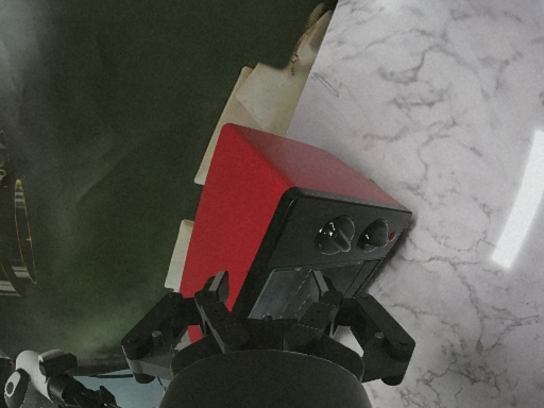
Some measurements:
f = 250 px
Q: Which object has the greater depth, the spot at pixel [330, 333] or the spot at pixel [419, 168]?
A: the spot at pixel [419, 168]
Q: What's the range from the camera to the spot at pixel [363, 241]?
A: 22.2 cm
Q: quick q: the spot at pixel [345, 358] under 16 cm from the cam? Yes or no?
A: yes
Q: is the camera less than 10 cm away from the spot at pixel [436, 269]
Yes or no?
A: no
